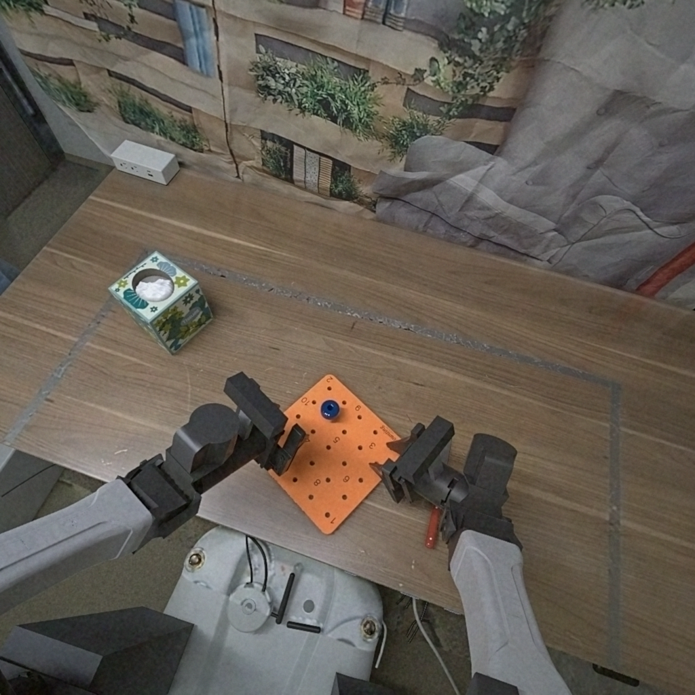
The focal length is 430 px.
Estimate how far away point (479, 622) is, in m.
0.372
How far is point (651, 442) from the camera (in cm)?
80.3
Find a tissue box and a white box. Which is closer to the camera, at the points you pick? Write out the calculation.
Tissue box: at (164, 309), depth ≈ 73.8 cm
White box: at (144, 157), depth ≈ 103.2 cm
Comparison: 73.8 < 103.2
Closer: tissue box
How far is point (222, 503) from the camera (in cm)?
71.4
